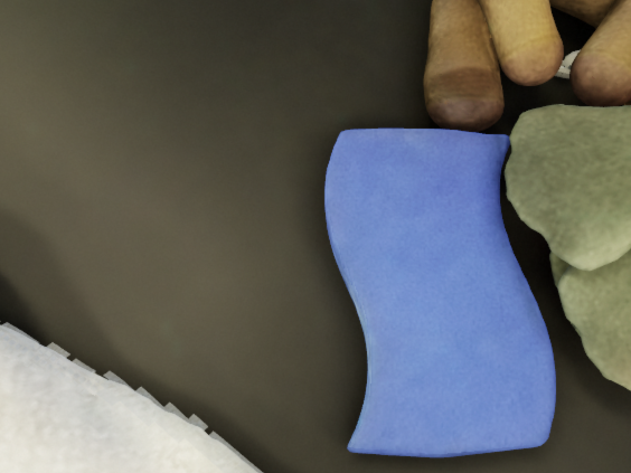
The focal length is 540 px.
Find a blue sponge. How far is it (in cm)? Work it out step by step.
Location: (406, 190)
Endpoints: (425, 128), (455, 455)
Size in pixels = sqrt((455 - 425)**2 + (455 - 128)**2) = 328 px
Actual size ~ 11.2 cm
Depth = focal length * actual size / size in pixels = 540 * 11.2 / 328 = 18.4 cm
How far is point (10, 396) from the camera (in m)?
0.140
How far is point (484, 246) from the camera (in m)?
0.190
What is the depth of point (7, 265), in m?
0.180
